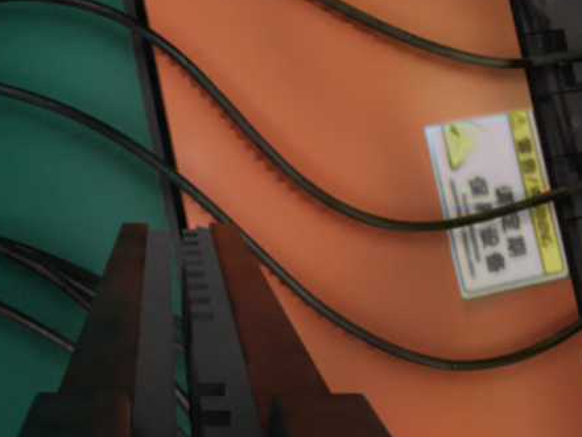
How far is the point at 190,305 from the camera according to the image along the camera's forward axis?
0.064 metres

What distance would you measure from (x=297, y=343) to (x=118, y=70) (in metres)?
0.212

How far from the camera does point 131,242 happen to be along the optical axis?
8.3 centimetres

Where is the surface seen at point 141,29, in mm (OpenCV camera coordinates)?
(-52, -65, 233)

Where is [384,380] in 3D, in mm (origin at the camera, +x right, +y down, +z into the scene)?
(33, 60, 254)

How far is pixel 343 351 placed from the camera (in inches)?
9.83

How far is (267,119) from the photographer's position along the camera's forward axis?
0.251 meters

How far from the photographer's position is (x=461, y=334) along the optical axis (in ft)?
0.884

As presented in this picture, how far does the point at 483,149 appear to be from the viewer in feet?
0.935

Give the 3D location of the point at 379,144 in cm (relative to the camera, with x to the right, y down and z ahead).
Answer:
(3.1, -2.7, 26.7)

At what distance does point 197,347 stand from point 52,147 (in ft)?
0.648

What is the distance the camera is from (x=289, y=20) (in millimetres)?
260

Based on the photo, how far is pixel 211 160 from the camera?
0.788 feet

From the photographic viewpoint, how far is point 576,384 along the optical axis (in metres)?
0.286
